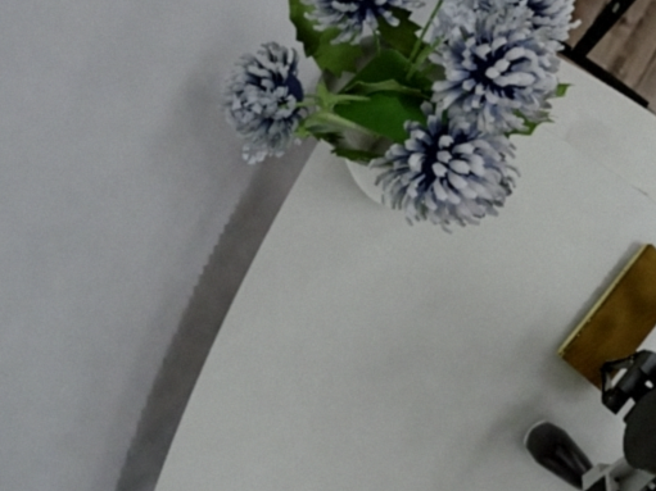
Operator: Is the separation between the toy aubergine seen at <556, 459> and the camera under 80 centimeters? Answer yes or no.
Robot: Yes.
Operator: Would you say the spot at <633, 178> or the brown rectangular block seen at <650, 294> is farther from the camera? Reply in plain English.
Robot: Depth comparison of the spot at <633, 178> and the brown rectangular block seen at <650, 294>: the farther is the spot at <633, 178>.
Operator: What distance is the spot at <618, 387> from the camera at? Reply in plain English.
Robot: The distance from the camera to the spot at <618, 387> is 34.5 centimeters.
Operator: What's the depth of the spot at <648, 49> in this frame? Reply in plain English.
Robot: The spot at <648, 49> sits 111.6 centimeters from the camera.
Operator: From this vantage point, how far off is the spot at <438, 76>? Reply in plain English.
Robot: The distance between the lens and the spot at <438, 76> is 26.8 centimeters.
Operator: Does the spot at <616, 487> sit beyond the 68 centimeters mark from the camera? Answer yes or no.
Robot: No.
